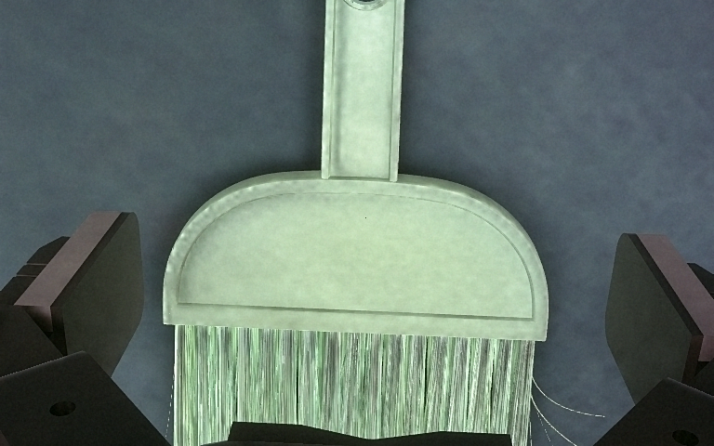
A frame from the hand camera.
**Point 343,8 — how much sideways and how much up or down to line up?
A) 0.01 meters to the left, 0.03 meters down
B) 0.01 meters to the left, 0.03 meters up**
B

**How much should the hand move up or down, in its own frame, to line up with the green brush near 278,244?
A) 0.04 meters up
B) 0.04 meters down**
B

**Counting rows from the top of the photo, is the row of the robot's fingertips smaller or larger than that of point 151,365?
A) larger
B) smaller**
B

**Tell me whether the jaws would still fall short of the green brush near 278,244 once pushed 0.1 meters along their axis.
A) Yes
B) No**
B

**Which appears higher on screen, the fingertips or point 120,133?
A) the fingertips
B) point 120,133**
B

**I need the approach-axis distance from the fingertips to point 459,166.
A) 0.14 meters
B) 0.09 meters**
B

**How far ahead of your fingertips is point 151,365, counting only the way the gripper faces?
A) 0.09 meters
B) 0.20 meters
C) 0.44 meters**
A

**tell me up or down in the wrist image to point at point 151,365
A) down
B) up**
A

